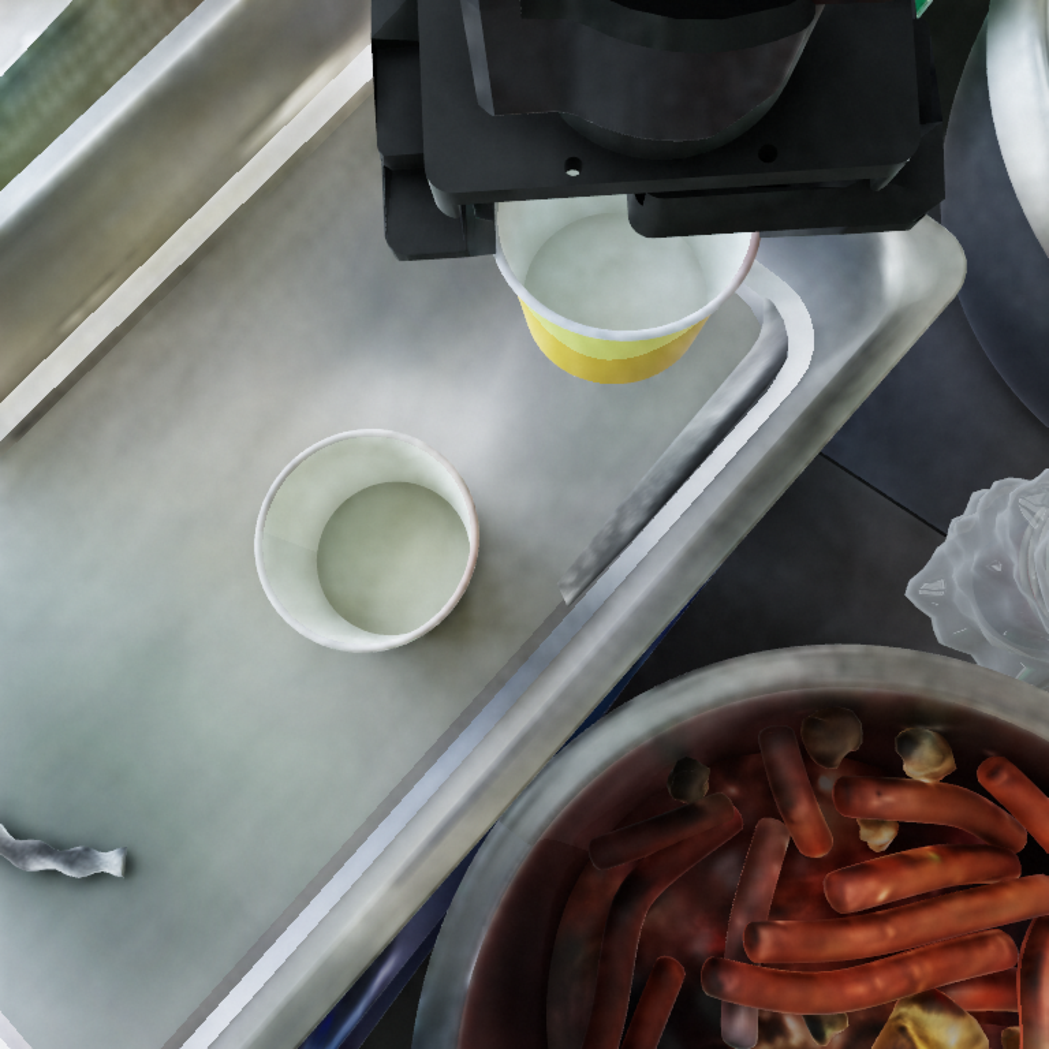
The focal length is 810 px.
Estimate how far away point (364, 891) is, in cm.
31.1
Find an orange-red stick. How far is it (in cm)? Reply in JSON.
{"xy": [917, 919], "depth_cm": 35.9}
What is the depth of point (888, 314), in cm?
31.4
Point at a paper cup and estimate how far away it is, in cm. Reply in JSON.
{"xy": [392, 562], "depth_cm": 36.8}
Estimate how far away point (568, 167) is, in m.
0.17
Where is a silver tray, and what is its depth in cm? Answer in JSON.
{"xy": [676, 473], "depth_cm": 37.5}
